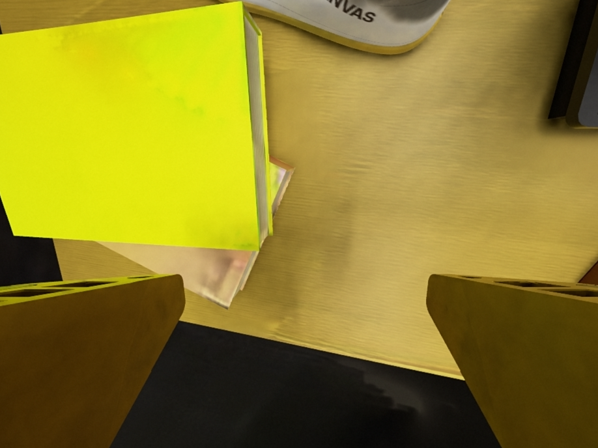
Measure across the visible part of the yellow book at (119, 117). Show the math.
Actual size ≈ 17.5 cm
Edges: (114, 19), (127, 242)
Size in the image = √((127 − 114)² + (242 − 19)²) = 223 px
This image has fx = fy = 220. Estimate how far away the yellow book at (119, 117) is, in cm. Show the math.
Distance = focal length × actual size ÷ size in the image = 220 × 17.5 ÷ 223 = 17.3 cm
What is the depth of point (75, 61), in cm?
17.2
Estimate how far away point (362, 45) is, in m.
0.193
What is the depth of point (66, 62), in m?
0.173
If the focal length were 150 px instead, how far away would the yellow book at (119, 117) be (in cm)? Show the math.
Distance = focal length × actual size ÷ size in the image = 150 × 17.5 ÷ 223 = 11.8 cm
